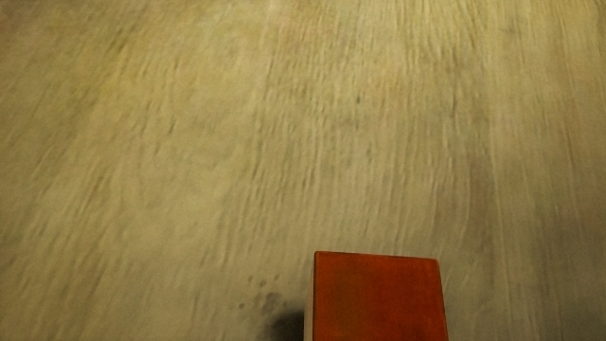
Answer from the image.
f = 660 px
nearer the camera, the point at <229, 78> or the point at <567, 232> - The point at <567, 232>
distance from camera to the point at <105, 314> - 22.5 cm
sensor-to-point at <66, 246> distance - 24.1 cm
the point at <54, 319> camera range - 22.2 cm
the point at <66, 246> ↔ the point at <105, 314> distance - 3.3 cm
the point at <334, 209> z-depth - 26.1 cm
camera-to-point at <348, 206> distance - 26.3 cm
